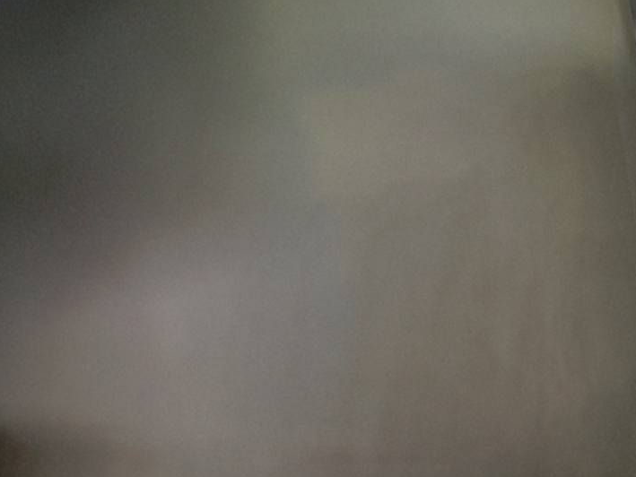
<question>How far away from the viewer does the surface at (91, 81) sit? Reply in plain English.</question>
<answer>I'd say 0.097m.</answer>
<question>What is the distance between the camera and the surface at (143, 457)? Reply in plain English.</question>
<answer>Somewhere near 0.087m.</answer>
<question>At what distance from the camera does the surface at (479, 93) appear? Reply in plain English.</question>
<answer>Around 0.091m.</answer>
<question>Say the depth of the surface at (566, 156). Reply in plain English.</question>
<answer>It's roughly 0.090m from the lens.</answer>
